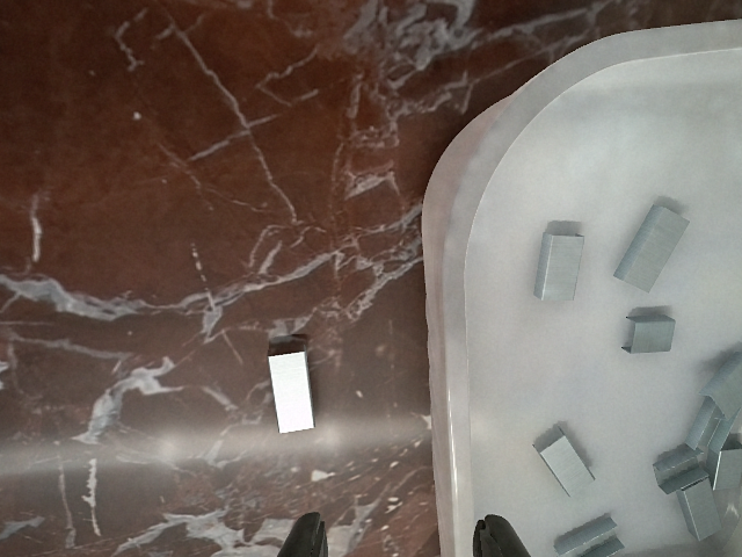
Up or down in image to aim the fingers at pixel (618,132):
up
three-part TCP move to pixel (210,272) (mm; count right and up and forward as positive):
(-59, +7, +91)
Wrist-cam up/down from the gripper's centerline toward pixel (99,152):
up
depth reading for pixel (618,132) (mm):
183
